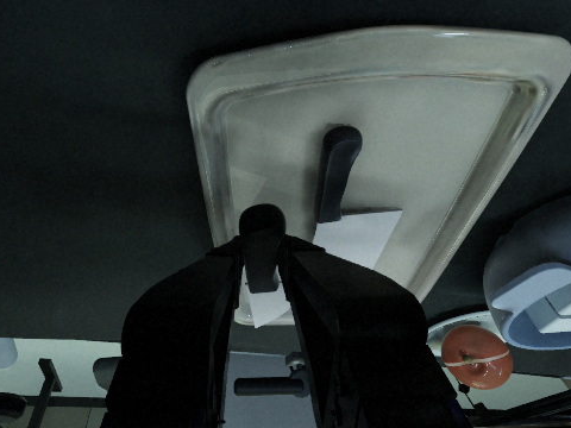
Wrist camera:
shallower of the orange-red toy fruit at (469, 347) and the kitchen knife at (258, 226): The kitchen knife.
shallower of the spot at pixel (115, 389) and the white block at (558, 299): The spot at pixel (115, 389).
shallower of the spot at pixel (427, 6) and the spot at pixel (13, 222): The spot at pixel (427, 6).
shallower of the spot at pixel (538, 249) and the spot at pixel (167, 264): The spot at pixel (538, 249).
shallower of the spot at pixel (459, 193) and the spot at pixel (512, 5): The spot at pixel (512, 5).
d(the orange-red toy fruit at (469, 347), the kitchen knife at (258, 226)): 27.9 cm.
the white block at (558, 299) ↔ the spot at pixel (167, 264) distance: 24.8 cm.
